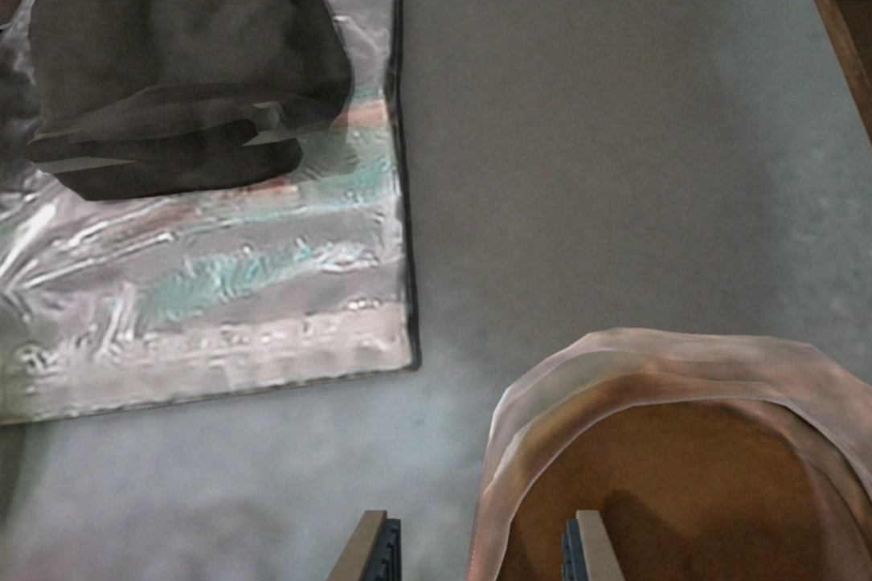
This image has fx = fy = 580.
1. if the hand moves 10 cm straight ahead, does it still fall short of point column 377, row 166
yes
2. left or right to line up w/ the dark grey cloth seen at column 219, row 74?
left
3. Looking at the gripper, is point column 377, row 166 off to its left or its right?
left
4. on the wrist cam picture how far up or down is the dark grey cloth seen at column 219, row 74 from where the fingers aim
Use centimeters.
up 11.8 cm
5. Estimate the sideways and vertical offset of point column 639, row 33 from the gripper's line of sight. Use centimeters.
right 7.3 cm and up 14.8 cm
6. how much to nudge the hand left or right for point column 203, row 473
Use centimeters.
left 11.9 cm
